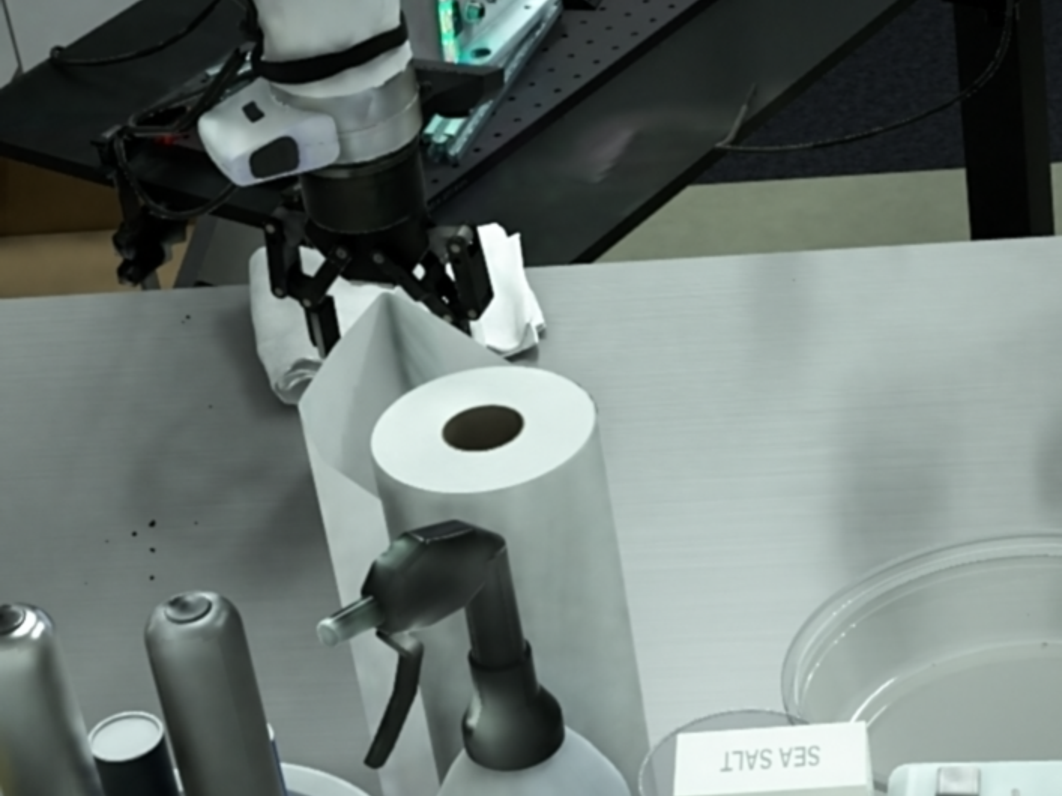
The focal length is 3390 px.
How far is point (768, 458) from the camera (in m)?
2.128
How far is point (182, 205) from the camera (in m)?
2.585
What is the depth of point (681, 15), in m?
2.708
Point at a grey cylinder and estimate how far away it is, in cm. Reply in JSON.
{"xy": [197, 723], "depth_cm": 169.1}
